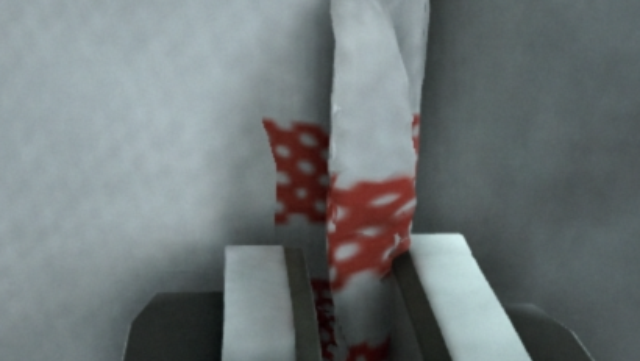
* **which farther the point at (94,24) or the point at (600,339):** the point at (600,339)
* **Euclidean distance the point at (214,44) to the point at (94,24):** 1.0 centimeters
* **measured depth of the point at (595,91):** 10.0 centimeters
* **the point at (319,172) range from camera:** 9.0 centimeters
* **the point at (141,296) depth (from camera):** 9.2 centimeters
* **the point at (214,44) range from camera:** 8.5 centimeters
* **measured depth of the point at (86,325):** 9.2 centimeters
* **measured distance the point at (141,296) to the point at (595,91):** 4.5 centimeters
